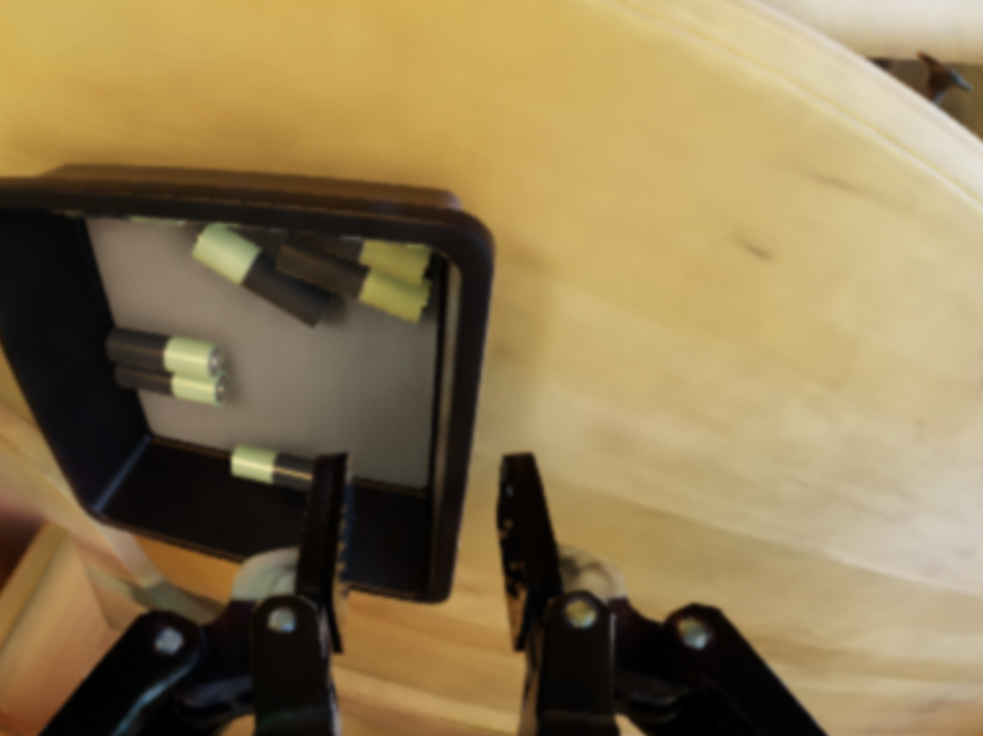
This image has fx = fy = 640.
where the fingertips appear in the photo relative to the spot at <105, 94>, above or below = below
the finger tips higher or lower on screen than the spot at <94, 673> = higher
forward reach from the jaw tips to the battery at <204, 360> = 9.2 centimetres
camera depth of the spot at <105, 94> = 18.7 centimetres
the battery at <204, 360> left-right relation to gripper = left
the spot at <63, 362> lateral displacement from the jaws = left by 14.0 centimetres
